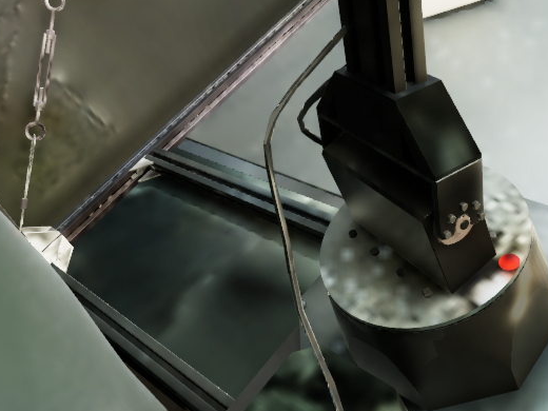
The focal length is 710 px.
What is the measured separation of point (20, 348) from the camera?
32.4 cm

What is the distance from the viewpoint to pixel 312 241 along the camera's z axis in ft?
1.98

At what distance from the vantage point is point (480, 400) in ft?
1.33

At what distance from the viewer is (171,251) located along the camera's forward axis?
26.35 inches

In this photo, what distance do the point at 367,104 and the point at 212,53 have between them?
1.660 feet

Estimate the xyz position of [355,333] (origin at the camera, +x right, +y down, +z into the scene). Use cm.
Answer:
(4.6, 7.1, 40.2)

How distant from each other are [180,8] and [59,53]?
14.8 centimetres

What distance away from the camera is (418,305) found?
0.37 meters

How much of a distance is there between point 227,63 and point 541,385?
55.8 cm

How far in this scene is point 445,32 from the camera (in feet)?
2.42

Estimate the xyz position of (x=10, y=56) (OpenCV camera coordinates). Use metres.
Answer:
(-0.246, -0.140, 0.663)

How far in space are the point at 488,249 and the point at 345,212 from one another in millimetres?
102

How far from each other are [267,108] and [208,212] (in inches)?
5.94

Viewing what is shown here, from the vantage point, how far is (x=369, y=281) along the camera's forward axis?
1.304ft

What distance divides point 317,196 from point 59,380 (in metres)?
0.35

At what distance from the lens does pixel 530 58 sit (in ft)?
2.13

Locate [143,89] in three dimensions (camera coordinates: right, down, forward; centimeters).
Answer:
(-14.1, -12.7, 76.8)

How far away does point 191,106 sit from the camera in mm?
805
